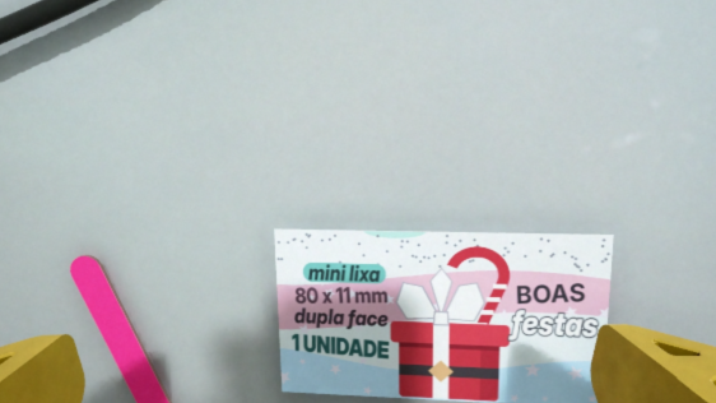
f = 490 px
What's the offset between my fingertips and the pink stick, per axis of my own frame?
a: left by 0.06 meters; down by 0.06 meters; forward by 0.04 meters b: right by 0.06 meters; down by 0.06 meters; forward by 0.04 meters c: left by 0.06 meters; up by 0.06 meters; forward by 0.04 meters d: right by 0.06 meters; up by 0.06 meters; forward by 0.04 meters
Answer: a
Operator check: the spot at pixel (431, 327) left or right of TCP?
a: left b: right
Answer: b
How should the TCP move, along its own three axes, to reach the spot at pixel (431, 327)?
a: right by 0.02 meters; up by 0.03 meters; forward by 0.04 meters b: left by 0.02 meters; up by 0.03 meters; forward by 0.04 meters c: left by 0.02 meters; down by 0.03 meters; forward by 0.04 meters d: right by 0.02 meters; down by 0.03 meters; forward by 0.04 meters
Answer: d
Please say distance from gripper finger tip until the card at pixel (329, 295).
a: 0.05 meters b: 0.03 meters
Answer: a
